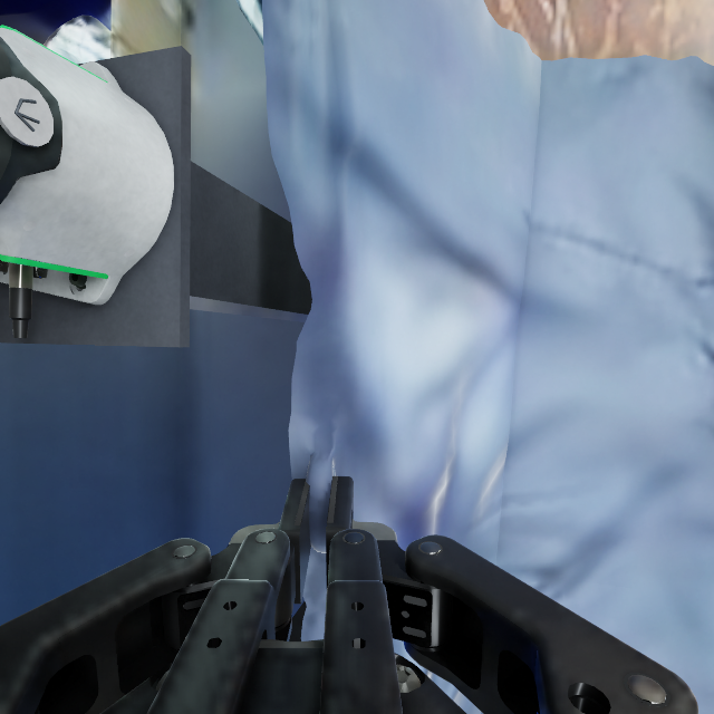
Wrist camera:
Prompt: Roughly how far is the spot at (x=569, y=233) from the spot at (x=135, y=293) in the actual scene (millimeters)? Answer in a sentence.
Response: My estimate is 312mm.

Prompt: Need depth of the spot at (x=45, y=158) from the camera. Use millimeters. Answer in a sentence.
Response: It's roughly 268mm from the lens.

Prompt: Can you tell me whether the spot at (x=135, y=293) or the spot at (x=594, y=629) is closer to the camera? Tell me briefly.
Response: The spot at (x=594, y=629), I think.

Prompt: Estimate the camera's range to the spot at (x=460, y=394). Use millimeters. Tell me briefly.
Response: Roughly 225mm from the viewpoint.

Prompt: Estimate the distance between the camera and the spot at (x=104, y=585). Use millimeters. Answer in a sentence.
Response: That's 98mm.

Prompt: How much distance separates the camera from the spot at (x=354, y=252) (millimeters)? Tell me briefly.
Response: About 177mm.

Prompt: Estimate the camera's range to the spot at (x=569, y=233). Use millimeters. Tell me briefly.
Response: 254mm.

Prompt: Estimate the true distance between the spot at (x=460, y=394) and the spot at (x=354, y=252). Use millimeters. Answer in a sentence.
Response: That's roughly 91mm.

